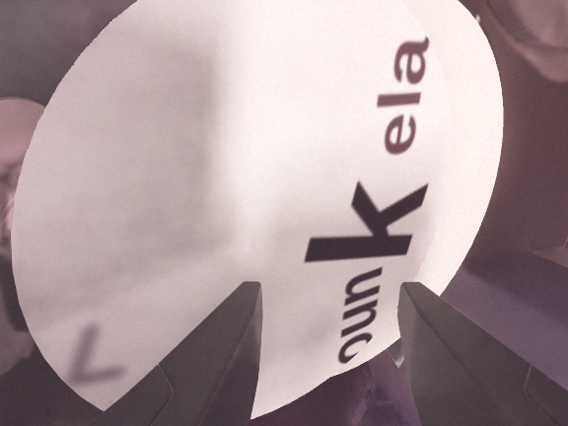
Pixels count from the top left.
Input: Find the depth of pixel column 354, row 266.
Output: Pixel column 354, row 266 lies at roughly 15.0 cm from the camera.
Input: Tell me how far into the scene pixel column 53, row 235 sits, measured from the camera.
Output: Pixel column 53, row 235 has a depth from the camera of 9.4 cm.
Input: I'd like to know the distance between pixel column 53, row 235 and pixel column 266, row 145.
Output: The distance from pixel column 53, row 235 to pixel column 266, row 145 is 5.2 cm.
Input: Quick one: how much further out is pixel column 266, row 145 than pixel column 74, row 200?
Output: The range offset of pixel column 266, row 145 beyond pixel column 74, row 200 is 2.1 cm.
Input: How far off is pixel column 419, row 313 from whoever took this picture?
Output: The estimated depth of pixel column 419, row 313 from the camera is 8.5 cm.
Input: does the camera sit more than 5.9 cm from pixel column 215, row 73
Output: yes
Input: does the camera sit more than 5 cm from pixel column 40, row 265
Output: yes
